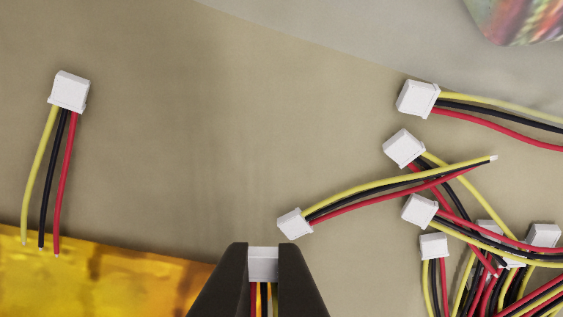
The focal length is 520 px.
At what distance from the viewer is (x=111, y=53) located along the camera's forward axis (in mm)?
101

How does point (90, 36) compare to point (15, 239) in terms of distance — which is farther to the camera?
point (15, 239)

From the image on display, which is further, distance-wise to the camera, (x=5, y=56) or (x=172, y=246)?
(x=172, y=246)

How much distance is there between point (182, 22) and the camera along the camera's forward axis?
97 millimetres

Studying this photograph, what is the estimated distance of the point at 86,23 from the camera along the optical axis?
0.319 ft

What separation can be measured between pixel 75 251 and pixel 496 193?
4.07 inches

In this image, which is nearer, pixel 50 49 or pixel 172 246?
pixel 50 49

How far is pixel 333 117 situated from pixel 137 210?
5.3 centimetres

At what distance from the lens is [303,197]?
12.3 centimetres

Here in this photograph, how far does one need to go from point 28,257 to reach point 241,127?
0.067 m

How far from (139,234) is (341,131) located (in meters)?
0.057

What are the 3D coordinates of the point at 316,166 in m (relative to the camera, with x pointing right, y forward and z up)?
(0.008, 0.118, -0.002)

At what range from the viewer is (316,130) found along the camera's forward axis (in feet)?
0.367

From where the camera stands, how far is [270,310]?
149 mm

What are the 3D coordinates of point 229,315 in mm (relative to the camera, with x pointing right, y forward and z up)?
(-7, 68, -20)

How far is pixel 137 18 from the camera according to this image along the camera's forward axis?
0.318 ft

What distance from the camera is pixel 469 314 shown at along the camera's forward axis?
144 millimetres
